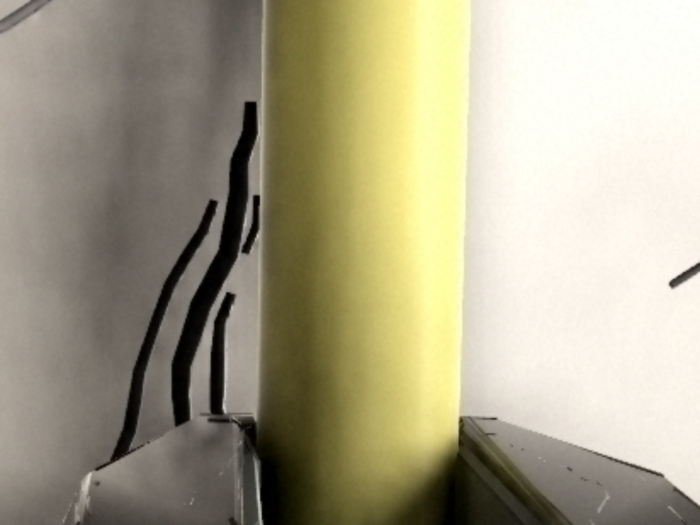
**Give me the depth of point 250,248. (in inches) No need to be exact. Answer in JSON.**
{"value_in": 4}

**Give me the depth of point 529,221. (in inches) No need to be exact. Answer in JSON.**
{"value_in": 5}

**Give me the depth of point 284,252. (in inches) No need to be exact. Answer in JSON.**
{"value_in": 4}

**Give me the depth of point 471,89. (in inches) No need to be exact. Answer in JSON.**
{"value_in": 4}

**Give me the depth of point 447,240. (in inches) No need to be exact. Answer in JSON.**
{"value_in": 4}

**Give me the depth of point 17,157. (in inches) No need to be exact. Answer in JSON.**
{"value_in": 4}

